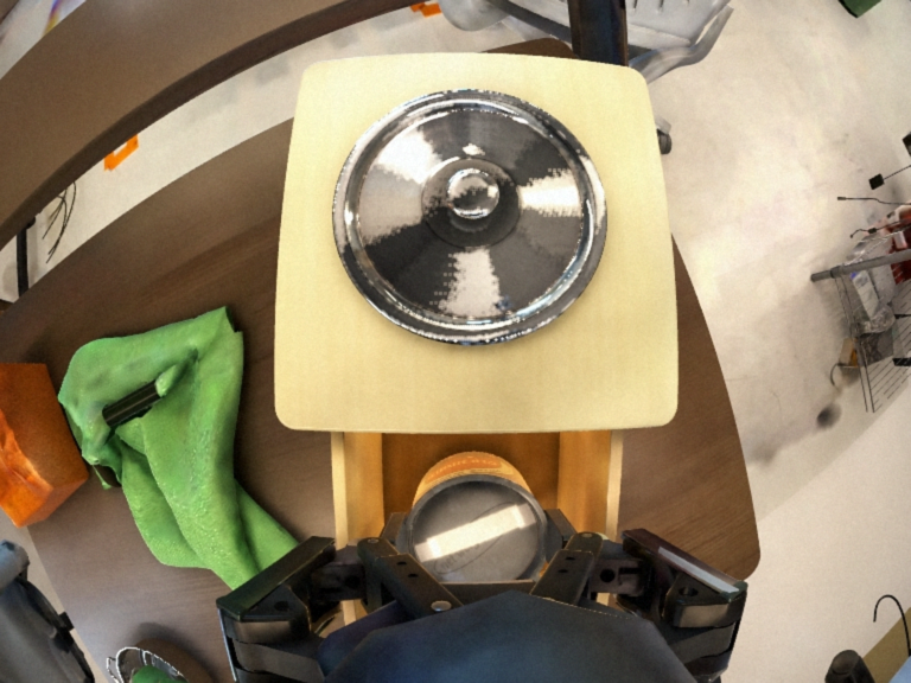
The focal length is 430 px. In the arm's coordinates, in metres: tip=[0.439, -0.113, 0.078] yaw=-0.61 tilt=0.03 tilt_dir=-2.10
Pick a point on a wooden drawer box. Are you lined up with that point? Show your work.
Wooden drawer box: at (392, 441)
Where the gripper would land: (472, 502)
Error right in the picture ≈ -0.046 m
Error up in the picture ≈ 0.033 m
Picture right, in the arm's axes = (cos(yaw), sin(yaw)) = (cos(-0.61), sin(-0.61)) = (0.820, -0.573)
Picture up, in the arm's axes = (-sin(yaw), cos(yaw)) = (0.573, 0.820)
Move = error right * picture right + error up * picture up = -0.046 * (0.820, -0.573) + 0.033 * (0.573, 0.820) = (-0.019, 0.053) m
Goal = tip + move = (0.439, -0.113) + (-0.019, 0.053) = (0.420, -0.060) m
Distance to move = sqrt((-0.019)^2 + 0.053^2) = 0.056 m
Lined up (within 0.02 m)? 0.056 >= 0.02, so no
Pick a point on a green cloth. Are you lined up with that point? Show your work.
Green cloth: at (186, 489)
Where the gripper would land: (472, 502)
Error right in the picture ≈ -0.174 m
Error up in the picture ≈ -0.002 m
Picture right, in the arm's axes = (cos(yaw), sin(yaw)) = (cos(-0.61), sin(-0.61)) = (0.820, -0.573)
Picture up, in the arm's axes = (-sin(yaw), cos(yaw)) = (0.573, 0.820)
Move = error right * picture right + error up * picture up = -0.174 * (0.820, -0.573) + (-0.002) * (0.573, 0.820) = (-0.144, 0.098) m
Goal = tip + move = (0.439, -0.113) + (-0.144, 0.098) = (0.295, -0.015) m
Distance to move = sqrt((-0.144)^2 + 0.098^2) = 0.174 m
Lined up (within 0.02 m)? 0.174 >= 0.02, so no
